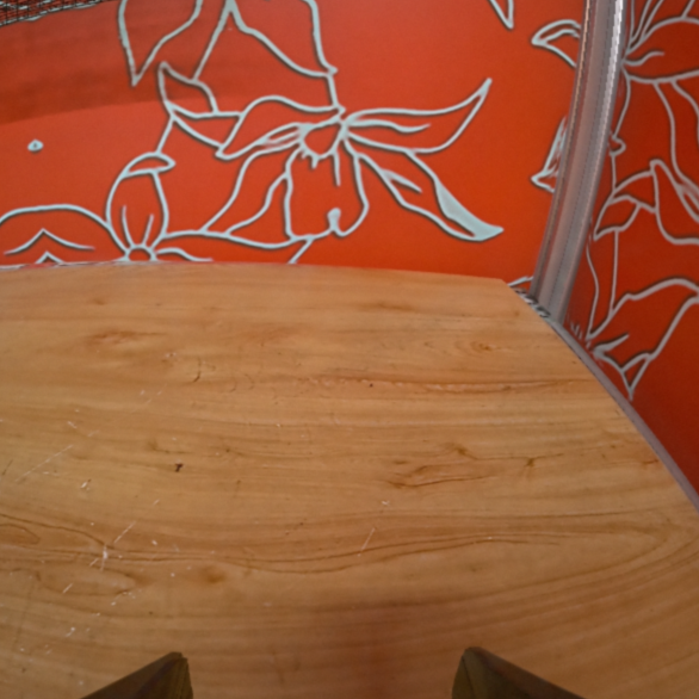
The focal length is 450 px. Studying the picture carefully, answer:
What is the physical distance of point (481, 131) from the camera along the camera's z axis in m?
0.416

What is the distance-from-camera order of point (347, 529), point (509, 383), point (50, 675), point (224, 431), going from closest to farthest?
1. point (50, 675)
2. point (347, 529)
3. point (224, 431)
4. point (509, 383)

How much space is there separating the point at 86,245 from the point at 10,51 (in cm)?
24.3

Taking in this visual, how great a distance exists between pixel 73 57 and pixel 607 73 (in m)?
0.543

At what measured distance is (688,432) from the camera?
0.292 meters

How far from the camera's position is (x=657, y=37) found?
0.928 feet

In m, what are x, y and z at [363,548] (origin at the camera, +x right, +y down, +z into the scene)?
(0.006, 0.082, 0.174)

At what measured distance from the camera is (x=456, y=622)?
0.478ft

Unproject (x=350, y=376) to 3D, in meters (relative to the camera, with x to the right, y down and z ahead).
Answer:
(0.000, 0.017, 0.283)

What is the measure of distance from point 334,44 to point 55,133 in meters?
0.294

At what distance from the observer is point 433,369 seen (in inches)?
11.81

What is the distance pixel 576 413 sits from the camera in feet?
0.891

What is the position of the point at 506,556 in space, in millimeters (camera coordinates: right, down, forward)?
(69, 89, 174)

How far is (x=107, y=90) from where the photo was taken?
1.150 feet

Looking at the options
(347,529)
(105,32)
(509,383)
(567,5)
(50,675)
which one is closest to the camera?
(50,675)

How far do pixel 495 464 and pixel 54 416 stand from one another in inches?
9.68

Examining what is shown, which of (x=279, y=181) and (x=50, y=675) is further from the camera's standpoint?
(x=279, y=181)

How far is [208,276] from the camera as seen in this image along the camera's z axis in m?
0.404

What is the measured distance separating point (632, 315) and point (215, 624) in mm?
418

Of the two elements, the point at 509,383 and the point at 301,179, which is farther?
the point at 301,179

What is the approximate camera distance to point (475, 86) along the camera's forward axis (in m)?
0.390

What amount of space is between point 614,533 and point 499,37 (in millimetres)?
440
